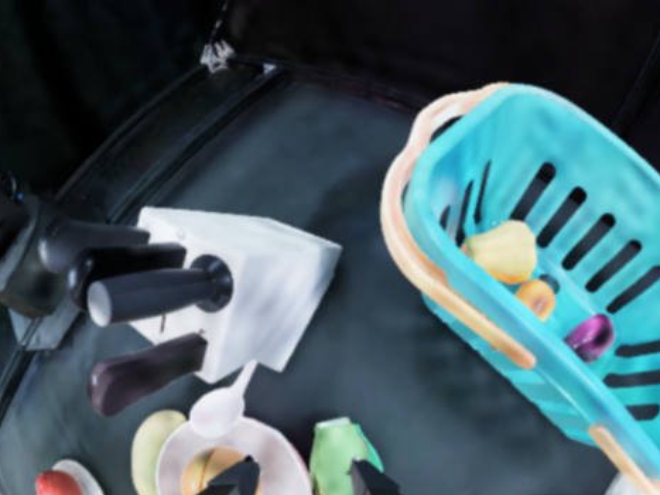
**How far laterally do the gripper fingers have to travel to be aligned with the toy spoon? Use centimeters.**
My estimate is 4.4 centimetres to the left.

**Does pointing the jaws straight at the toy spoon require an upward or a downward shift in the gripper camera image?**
The answer is up.

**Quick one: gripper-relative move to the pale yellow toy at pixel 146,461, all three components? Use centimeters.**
I'd say 12.1 centimetres to the left, 4.7 centimetres down and 3.8 centimetres forward.

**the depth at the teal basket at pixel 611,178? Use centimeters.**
Roughly 14.6 centimetres from the viewpoint.

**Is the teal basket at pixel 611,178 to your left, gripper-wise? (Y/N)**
N.

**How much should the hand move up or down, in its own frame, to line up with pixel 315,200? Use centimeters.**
The TCP, moving up or down in the end effector's frame to center on pixel 315,200, needs to go 15.3 centimetres up.

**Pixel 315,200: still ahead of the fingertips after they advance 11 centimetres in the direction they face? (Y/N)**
Y.

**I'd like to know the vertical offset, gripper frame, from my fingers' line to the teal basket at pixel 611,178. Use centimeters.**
Looks like 16.3 centimetres up.

